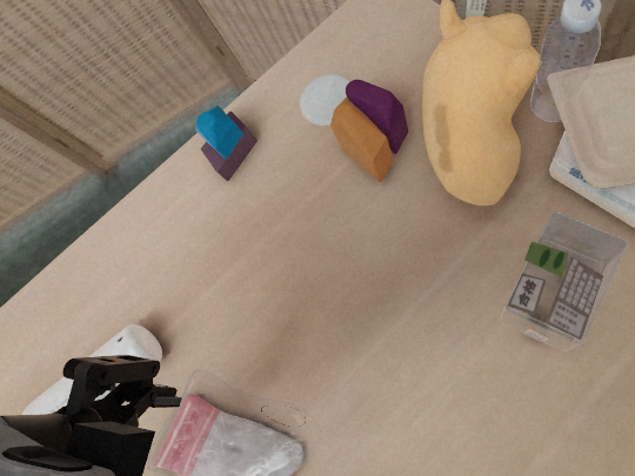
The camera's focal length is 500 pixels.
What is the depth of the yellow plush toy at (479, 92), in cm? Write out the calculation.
True size ≈ 10.6 cm
Opposite edges: (423, 81), (520, 101)
Apparent size = √((520 - 423)² + (101 - 81)²) = 99 px
Distance = focal length × true size / apparent size = 500 × 10.6 / 99 = 53.5 cm
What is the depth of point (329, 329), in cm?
53.8
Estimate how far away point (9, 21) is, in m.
1.061
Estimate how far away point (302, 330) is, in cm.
54.1
